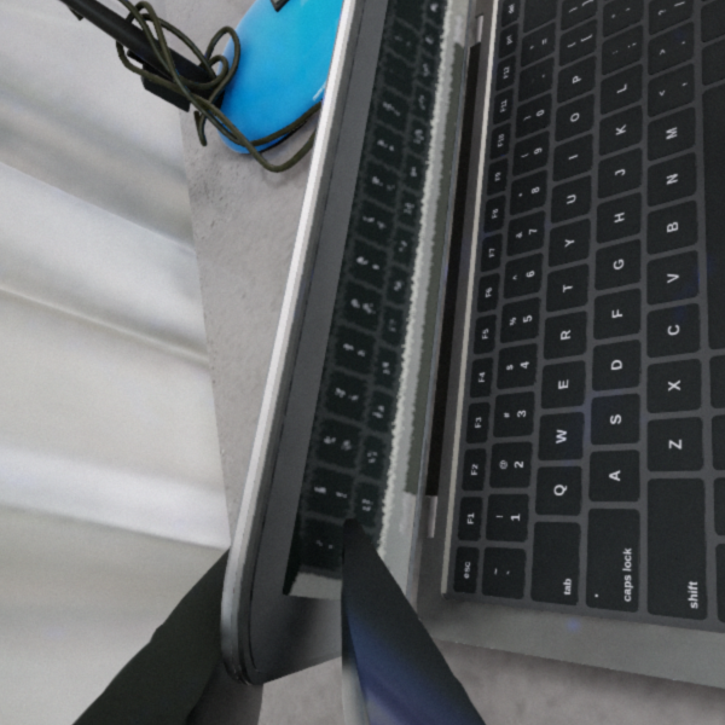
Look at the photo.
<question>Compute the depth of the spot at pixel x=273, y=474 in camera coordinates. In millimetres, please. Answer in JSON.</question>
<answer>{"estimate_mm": 65}</answer>
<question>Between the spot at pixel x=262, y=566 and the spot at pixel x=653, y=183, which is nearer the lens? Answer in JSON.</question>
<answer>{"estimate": "spot at pixel x=262, y=566"}</answer>
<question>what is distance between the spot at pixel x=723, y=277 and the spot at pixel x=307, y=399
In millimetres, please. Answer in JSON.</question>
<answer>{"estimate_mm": 183}</answer>
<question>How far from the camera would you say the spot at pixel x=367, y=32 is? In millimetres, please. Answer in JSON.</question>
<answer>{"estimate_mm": 85}</answer>
